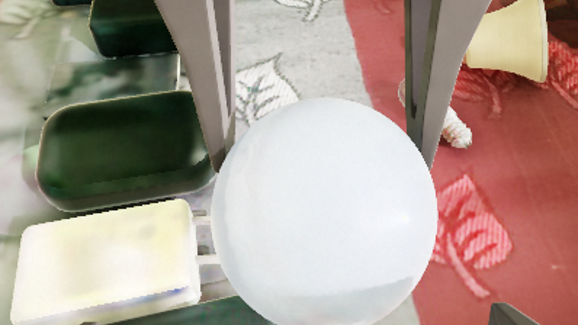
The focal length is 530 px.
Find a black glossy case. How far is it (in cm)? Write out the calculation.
Position in the image: (150, 142)
Opposite edges: (113, 98), (130, 202)
Size in pixels = sqrt((130 - 113)**2 + (202 - 98)**2) = 105 px
Actual size ~ 5.6 cm
Depth = focal length * actual size / size in pixels = 530 * 5.6 / 105 = 28.3 cm
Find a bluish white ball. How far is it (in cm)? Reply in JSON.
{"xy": [324, 240], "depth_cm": 11.2}
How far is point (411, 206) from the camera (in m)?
0.121
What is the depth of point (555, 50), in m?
0.354
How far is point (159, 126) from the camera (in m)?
0.268
